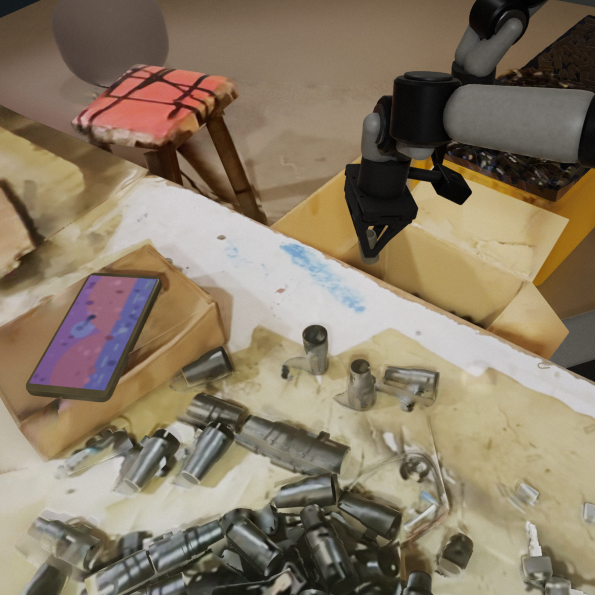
In this image, which is closer: the phone at x=107, y=322 or the point at x=384, y=255?
phone at x=107, y=322

Estimate how far from the lens the point at x=368, y=261 is. Measure in m. Number only.
0.837

camera to the point at x=420, y=228 distance pls
Measure in m. Number only.
1.141

At what distance from the camera does the dark grey fitting at x=319, y=360 appear (m)? Number only.
0.581

